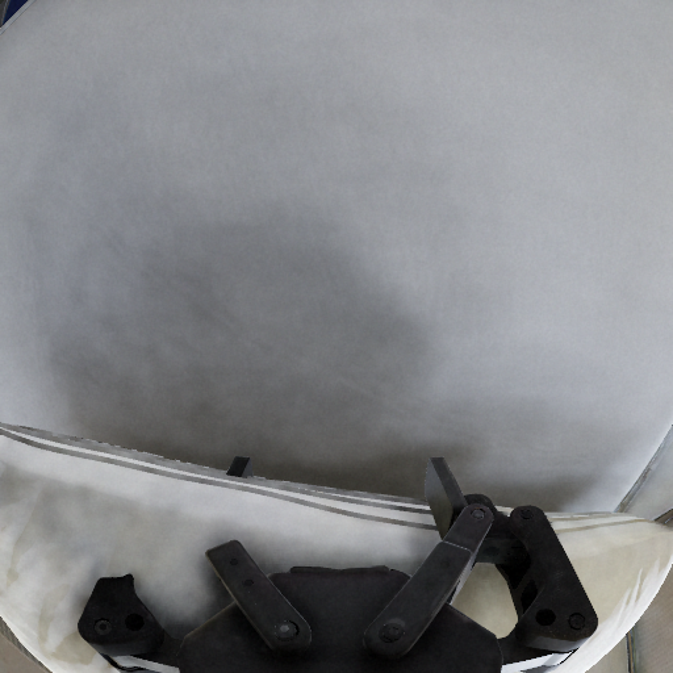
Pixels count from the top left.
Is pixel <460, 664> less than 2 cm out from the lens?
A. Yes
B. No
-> B
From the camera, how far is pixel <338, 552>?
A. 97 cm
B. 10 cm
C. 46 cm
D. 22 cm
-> B
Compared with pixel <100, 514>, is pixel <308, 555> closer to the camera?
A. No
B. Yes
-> A
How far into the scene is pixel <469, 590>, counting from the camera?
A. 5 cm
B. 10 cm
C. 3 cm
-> B
